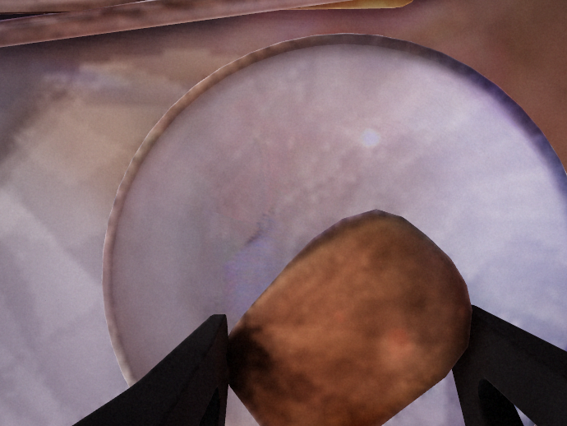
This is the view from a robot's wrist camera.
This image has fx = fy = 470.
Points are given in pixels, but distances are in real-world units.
Q: Please estimate how far pixel (377, 104) lies from pixel (345, 71).
A: Roughly 2.0 centimetres.
Q: From where this photo was taken, how far away is pixel (317, 386)?
A: Roughly 8.6 centimetres.
Q: Checking: how far is pixel (436, 101) from my camera right now?
A: Roughly 13.5 centimetres.
Q: What is the true 3D distance from pixel (317, 386) to pixel (478, 187)?
A: Roughly 9.4 centimetres.
Q: Range to pixel (478, 187)?
A: Roughly 14.9 centimetres.
